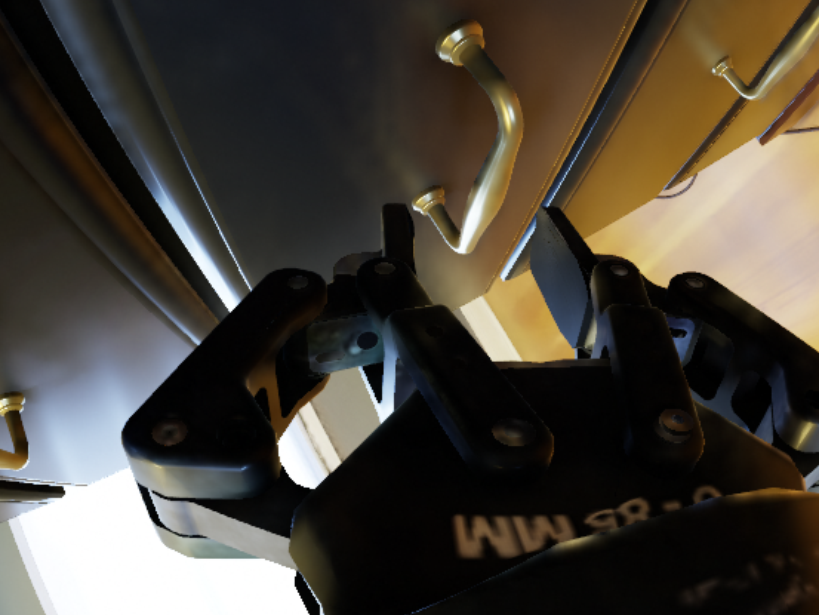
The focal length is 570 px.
### Given the gripper's current pointing direction, how far ahead of the fingertips is the spot at pixel (373, 187)?
A: 5 cm
B: 10 cm
A

### In the gripper's frame of reference, is the spot at pixel (77, 360) up or down from the jaws' axis, and how much?
A: down by 6 cm
B: up by 6 cm
A

### gripper has to go left to reach the spot at pixel (77, 360)?
A: Yes
B: No
A

### how much to nudge the hand left or right for the spot at pixel (373, 187)
A: left by 3 cm
B: right by 3 cm
A

